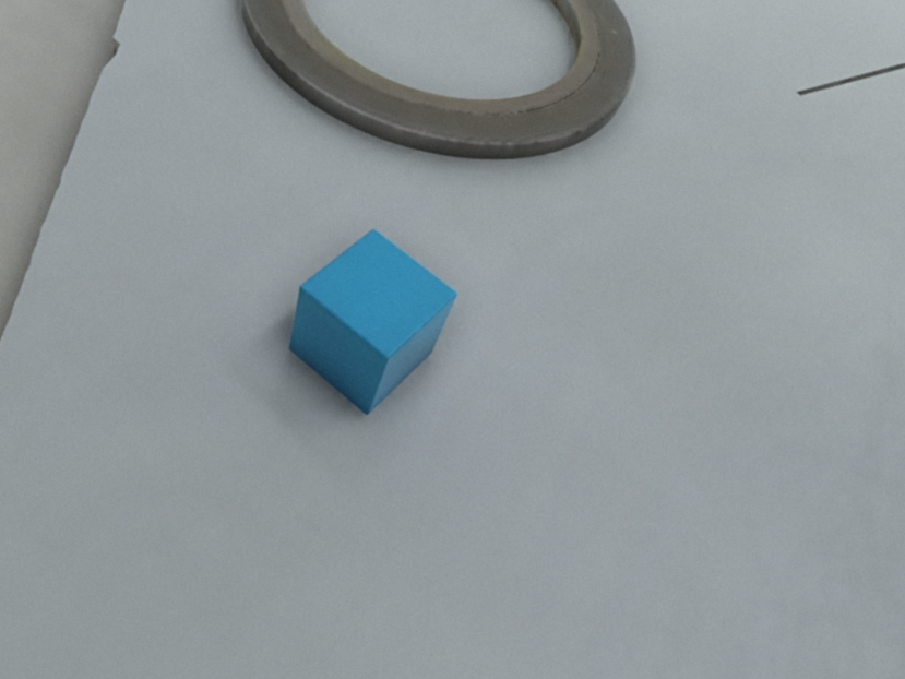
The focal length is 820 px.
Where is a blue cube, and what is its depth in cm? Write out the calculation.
Position in the image: (371, 342)
Opposite edges: (318, 374), (415, 260)
Apparent size = sqrt((415 - 318)**2 + (374 - 260)**2) = 150 px
Real size ~ 2.7 cm
Depth = focal length * real size / apparent size = 820 * 2.7 / 150 = 14.8 cm
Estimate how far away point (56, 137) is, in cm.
18.8
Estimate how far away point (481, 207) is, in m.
0.186
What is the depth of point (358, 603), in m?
0.129
